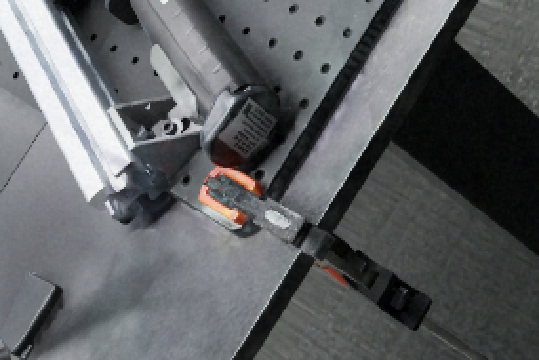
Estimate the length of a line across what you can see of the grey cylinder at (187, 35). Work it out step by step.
Actual span ≈ 5.2 cm
Opposite edges: (150, 61), (216, 16)
Span in pixels = √((216 - 150)² + (61 - 16)²) = 80 px
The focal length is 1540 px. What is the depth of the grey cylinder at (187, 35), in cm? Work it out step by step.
Depth = focal length · actual span / span in pixels = 1540 · 5.2 / 80 = 100.1 cm
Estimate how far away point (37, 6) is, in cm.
106.4
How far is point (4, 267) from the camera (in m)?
1.043
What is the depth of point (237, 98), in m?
0.907
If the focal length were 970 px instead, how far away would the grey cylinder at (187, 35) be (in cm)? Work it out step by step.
Depth = focal length · actual span / span in pixels = 970 · 5.2 / 80 = 63.0 cm
